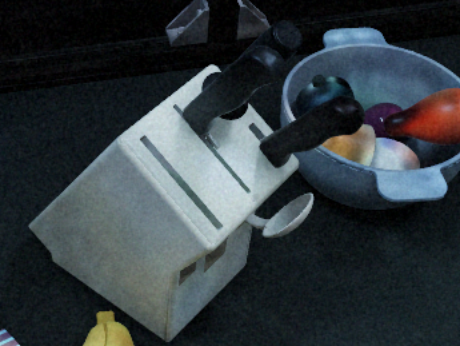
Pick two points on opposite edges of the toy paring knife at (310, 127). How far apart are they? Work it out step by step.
Real size: about 1.5 cm
Edges: (304, 113), (319, 145)
Apparent size = sqrt((319 - 304)^2 + (145 - 113)^2) = 35 px
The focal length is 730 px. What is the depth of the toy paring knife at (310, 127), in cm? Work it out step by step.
Distance from the camera = focal length * real size / apparent size = 730 * 1.5 / 35 = 31.3 cm
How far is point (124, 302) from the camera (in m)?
0.405
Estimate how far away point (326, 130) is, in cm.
30.4
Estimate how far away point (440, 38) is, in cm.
57.6
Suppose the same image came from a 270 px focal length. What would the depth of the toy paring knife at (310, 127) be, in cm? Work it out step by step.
Distance from the camera = focal length * real size / apparent size = 270 * 1.5 / 35 = 11.6 cm
